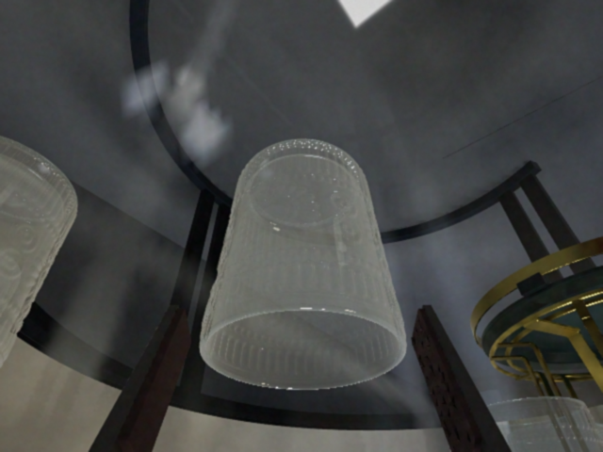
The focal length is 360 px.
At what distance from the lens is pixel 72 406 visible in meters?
0.60

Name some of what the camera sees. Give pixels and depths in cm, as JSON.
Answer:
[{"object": "clear drinking glass", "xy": [284, 280], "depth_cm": 11.5}, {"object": "gold cup rack", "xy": [510, 339], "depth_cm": 31.6}]

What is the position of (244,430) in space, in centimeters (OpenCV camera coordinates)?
(-13.6, 49.0, 85.5)

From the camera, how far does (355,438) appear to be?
1.20 metres

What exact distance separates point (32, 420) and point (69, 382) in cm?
7.0

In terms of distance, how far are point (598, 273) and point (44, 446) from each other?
73.5 centimetres

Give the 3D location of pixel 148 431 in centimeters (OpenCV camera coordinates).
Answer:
(-4.7, 6.4, 11.1)

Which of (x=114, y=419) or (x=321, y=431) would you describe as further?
(x=321, y=431)

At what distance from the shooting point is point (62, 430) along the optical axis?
575 millimetres

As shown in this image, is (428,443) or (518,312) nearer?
(518,312)

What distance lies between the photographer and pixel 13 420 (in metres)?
0.53

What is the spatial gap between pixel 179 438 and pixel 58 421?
0.23 metres

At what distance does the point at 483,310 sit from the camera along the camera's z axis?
0.29 m

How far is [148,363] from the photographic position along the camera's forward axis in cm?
11.9

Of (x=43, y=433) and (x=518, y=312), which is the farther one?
(x=43, y=433)

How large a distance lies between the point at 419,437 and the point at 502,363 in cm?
151.4

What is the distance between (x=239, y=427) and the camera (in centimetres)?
84.7

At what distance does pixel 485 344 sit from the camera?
1.005 ft
